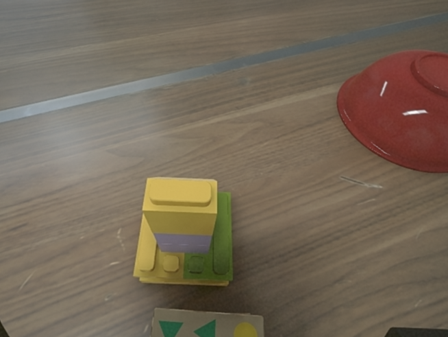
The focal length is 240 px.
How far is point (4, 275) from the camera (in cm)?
18.2
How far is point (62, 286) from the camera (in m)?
0.18
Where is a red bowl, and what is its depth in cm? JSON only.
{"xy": [428, 112], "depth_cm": 21.5}
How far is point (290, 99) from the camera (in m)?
0.28
